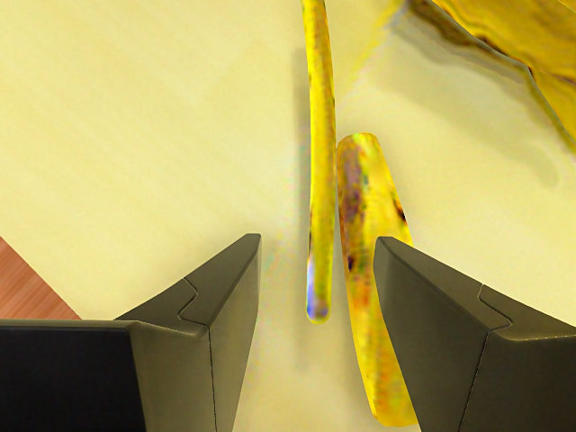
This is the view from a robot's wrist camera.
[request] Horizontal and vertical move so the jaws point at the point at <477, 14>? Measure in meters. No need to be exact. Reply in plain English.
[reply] The horizontal and vertical correction to target the point at <477, 14> is 0.05 meters to the right and 0.06 meters up.
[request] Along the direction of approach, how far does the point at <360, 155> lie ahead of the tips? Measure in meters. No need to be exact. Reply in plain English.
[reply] The forward offset of the point at <360, 155> from the gripper's fingertips along the tool axis is 0.03 meters.
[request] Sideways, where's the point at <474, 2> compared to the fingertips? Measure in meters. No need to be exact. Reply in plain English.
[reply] Relative to the jaws, the side-to-side position of the point at <474, 2> is 0.05 meters to the right.
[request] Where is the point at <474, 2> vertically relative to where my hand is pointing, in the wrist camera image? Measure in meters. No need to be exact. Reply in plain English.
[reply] In the wrist view, the vertical jog that puts the tool tip in line with the point at <474, 2> is 0.07 meters up.
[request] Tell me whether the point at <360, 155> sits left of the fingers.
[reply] nope
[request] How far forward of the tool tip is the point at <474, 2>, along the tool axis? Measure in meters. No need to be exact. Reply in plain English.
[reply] Looking down the gripper's axis, the fingertips are behind the point at <474, 2> by 0.05 meters.
